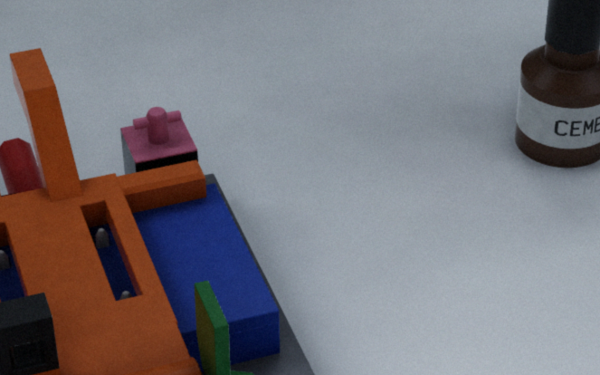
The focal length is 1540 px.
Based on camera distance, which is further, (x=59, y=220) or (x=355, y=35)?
(x=355, y=35)

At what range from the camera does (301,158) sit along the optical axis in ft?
2.12

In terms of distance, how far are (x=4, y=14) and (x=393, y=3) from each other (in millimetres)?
187

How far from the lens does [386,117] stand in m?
0.67

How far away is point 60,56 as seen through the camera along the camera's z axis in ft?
2.33

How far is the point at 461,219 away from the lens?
2.006 feet

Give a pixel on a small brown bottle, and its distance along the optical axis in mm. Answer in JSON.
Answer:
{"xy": [580, 31], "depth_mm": 607}

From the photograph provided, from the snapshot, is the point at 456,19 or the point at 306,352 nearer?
the point at 306,352

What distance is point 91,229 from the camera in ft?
1.83

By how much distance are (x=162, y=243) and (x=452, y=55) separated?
8.40 inches

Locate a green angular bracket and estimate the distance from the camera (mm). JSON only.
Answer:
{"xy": [219, 359], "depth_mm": 464}

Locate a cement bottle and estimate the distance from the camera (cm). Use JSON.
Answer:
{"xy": [571, 98], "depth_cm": 61.6}

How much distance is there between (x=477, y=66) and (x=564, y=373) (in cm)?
19.9

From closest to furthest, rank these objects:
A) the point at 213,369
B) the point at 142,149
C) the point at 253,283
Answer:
the point at 213,369 → the point at 253,283 → the point at 142,149

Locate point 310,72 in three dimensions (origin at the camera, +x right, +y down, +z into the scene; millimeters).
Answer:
(5, -52, 698)

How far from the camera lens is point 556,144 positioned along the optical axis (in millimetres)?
631

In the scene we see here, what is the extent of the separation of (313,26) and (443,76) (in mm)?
73

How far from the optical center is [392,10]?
740 millimetres

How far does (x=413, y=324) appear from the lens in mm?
563

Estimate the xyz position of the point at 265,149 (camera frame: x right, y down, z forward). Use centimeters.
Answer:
(-1.5, -1.6, 65.0)
